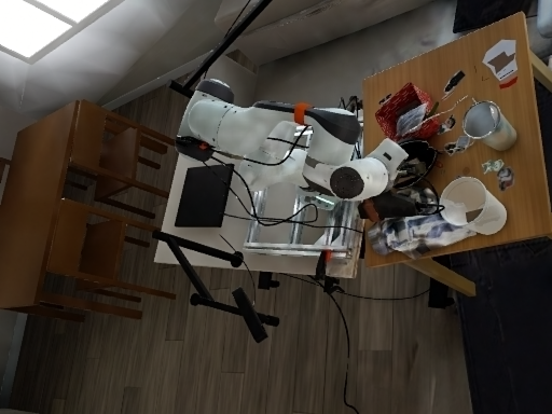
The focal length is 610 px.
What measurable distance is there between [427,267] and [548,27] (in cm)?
95.7

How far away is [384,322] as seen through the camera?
2.673 metres

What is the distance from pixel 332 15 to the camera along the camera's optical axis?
280.8 cm

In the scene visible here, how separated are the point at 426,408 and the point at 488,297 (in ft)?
2.286

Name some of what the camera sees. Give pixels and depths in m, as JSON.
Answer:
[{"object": "grey packet", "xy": [406, 125], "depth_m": 1.598}, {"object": "translucent plastic bin", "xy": [494, 215], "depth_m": 1.370}, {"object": "silver metal cup", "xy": [495, 137], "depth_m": 1.407}]

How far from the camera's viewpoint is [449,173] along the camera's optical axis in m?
1.569

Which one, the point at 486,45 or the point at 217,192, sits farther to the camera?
the point at 217,192

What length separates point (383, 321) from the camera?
2679 millimetres

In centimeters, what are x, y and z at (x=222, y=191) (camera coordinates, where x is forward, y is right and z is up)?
(255.2, -22.5, 6.6)

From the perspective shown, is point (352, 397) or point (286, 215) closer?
point (286, 215)

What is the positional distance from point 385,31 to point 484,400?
1637mm

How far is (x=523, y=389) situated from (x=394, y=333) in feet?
2.791

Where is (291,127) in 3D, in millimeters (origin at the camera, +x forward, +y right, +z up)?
(1805, 47, 236)

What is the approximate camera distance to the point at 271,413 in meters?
2.974

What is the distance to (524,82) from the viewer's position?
58.80 inches

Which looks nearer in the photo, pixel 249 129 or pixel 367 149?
pixel 249 129

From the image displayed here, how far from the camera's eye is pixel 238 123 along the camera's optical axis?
4.529 feet

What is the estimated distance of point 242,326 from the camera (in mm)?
3292
